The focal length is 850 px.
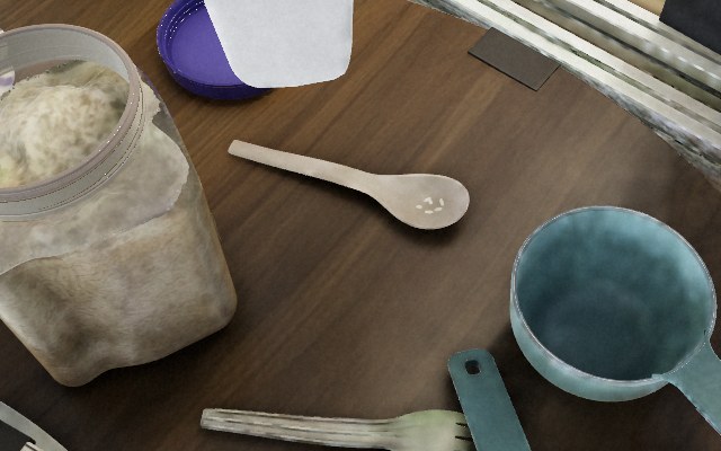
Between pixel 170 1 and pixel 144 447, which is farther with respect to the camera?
pixel 170 1

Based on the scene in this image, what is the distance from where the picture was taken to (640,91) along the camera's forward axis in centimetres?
79.5

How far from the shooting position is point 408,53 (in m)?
0.548

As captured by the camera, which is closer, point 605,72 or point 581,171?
point 581,171

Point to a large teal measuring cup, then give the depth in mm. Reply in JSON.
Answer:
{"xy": [615, 332], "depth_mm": 437}

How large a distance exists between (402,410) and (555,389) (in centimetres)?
7.7

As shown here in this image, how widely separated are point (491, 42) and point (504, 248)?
0.153m

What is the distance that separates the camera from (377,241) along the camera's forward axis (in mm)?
473

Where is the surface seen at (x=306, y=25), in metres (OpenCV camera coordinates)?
(-0.016, -0.060, 0.256)

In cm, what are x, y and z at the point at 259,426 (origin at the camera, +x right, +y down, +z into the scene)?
(-4.9, 9.8, 41.6)

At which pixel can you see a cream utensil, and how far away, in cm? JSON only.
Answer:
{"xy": [303, 427], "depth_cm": 41.3}

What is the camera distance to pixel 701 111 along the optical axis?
780 millimetres

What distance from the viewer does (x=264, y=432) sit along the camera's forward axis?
0.413 metres

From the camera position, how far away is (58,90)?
0.372 meters

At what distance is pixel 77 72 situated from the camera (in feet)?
1.291

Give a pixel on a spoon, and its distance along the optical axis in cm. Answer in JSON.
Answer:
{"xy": [442, 199], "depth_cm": 48.3}

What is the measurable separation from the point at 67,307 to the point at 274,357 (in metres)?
0.108

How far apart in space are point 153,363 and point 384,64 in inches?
9.30

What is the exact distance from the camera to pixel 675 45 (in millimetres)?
824

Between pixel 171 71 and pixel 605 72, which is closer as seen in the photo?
pixel 171 71
